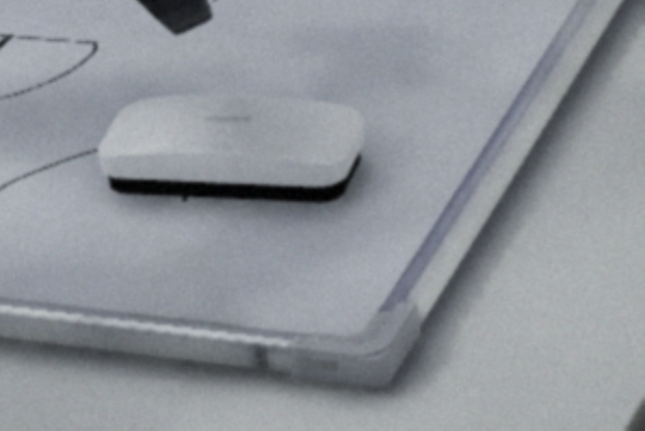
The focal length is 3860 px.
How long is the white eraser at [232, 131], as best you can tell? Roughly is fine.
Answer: 13 cm
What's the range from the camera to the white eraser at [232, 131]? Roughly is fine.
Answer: 192 cm
